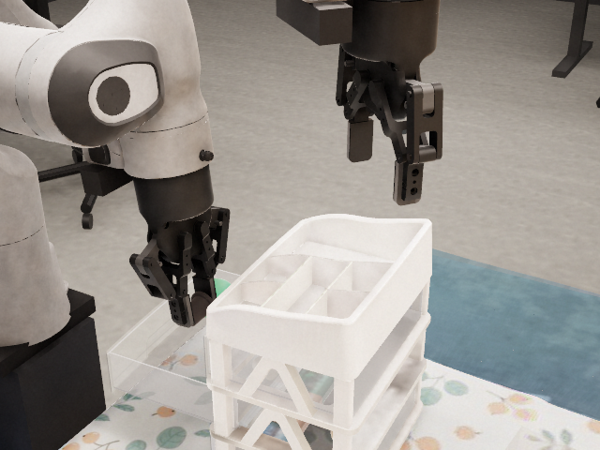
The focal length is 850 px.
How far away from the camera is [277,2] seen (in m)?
0.668

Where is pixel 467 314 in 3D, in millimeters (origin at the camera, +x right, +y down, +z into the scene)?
(230, 123, 1174)

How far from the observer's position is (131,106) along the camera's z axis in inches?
28.07

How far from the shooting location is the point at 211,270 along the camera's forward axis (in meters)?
0.894

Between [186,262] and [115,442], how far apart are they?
242 mm

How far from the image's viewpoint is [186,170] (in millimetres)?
793

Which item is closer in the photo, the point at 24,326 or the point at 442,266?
the point at 24,326

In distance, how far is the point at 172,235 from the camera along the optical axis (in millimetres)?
833

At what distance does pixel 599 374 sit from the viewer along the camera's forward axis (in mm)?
1056

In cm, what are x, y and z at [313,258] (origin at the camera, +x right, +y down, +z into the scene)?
(1.4, 3.4, 86.6)

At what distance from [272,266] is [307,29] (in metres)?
0.335

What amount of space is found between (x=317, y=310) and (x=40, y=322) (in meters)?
0.458

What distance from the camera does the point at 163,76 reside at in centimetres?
75.1

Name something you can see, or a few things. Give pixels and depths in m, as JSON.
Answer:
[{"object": "white drawer organizer", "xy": [340, 295], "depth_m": 0.795}]

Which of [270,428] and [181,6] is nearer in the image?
[181,6]

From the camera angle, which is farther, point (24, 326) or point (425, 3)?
point (24, 326)

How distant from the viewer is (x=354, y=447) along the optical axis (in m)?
0.840

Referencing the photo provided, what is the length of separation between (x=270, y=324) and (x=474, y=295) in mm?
531
